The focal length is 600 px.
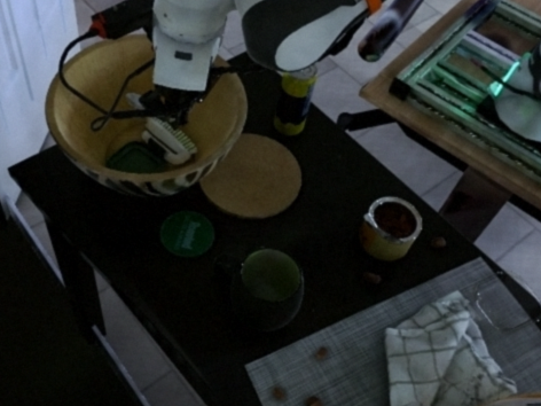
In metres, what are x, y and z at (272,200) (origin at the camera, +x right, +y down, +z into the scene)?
(0.002, -0.005, 1.029)

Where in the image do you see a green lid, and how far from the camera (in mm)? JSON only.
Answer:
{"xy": [180, 236], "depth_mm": 967}

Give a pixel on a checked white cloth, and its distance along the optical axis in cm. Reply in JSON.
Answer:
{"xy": [459, 366], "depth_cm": 84.8}

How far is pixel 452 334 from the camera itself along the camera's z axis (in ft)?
2.84

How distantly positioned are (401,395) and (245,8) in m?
0.54

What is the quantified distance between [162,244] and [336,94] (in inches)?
57.30

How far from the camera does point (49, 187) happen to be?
0.99 metres

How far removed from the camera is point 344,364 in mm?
888

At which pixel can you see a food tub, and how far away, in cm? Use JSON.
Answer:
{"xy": [392, 247], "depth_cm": 96.5}

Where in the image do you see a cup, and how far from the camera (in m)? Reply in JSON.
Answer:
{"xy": [274, 278], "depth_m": 0.926}

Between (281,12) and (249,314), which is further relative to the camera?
(249,314)

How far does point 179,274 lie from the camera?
3.066 ft

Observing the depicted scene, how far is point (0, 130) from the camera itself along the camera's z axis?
1.59 m

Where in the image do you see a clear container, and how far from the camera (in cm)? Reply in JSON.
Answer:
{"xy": [501, 290], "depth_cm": 99.5}

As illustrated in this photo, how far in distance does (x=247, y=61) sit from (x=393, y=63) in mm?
319

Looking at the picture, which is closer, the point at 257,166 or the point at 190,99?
the point at 190,99

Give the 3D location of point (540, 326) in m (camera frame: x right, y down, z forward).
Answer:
(0.415, 0.190, 0.972)

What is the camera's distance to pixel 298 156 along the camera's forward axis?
110.3 cm

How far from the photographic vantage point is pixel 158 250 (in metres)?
0.95

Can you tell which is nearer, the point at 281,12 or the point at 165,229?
the point at 281,12

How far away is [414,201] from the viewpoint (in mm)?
1080

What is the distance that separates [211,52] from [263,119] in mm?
440
